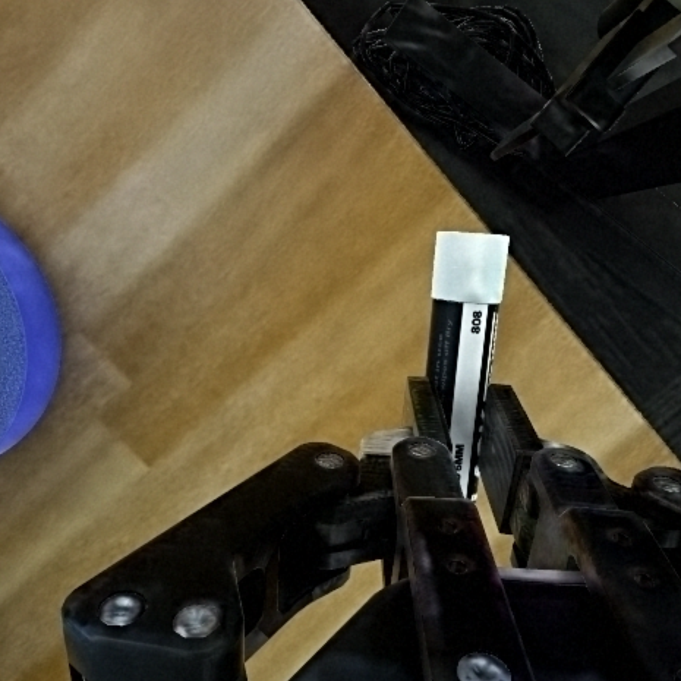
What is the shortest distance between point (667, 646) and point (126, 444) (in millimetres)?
197

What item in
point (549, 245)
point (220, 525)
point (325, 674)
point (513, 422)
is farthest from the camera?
point (549, 245)

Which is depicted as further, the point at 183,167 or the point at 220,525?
the point at 183,167

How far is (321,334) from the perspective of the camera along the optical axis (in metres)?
0.225

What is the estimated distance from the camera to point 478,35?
872 mm

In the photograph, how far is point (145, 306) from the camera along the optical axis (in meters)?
0.225

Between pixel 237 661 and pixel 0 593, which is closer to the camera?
pixel 237 661

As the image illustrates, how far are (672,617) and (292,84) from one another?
0.189 metres

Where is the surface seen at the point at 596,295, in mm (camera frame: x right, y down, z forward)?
(386, -67, 956)

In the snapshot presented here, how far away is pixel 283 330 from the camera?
22.5 centimetres

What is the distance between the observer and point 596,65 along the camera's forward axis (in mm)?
244

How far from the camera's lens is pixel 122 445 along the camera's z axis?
0.232 metres

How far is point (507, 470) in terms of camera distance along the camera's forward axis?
0.453ft

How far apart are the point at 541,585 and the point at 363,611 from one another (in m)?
0.028

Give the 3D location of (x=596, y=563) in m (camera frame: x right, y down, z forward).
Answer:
(0.037, 0.033, 0.090)

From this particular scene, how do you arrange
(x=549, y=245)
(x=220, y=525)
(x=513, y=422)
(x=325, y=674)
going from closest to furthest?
(x=325, y=674), (x=220, y=525), (x=513, y=422), (x=549, y=245)

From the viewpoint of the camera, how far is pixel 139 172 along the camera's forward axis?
21.8 cm

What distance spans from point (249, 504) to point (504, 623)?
0.149 feet

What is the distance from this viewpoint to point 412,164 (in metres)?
0.217

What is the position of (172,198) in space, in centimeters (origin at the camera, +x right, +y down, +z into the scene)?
(-5.7, -4.8, 22.0)

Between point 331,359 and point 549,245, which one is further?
point 549,245

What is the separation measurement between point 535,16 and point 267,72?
32.72 inches

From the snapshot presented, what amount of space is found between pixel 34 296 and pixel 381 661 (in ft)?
0.587
